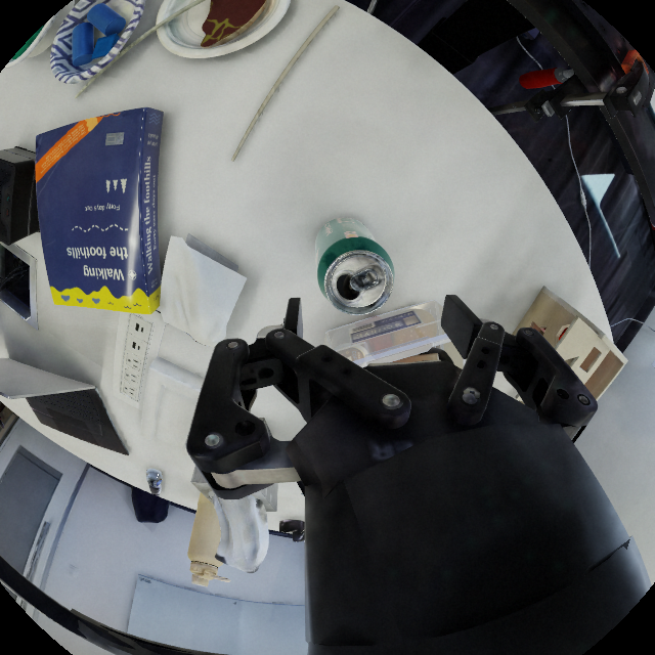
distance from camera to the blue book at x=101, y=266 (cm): 27
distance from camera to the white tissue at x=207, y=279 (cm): 29
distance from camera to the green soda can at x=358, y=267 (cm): 21
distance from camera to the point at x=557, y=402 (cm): 7
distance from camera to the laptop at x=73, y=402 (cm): 43
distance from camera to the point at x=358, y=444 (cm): 7
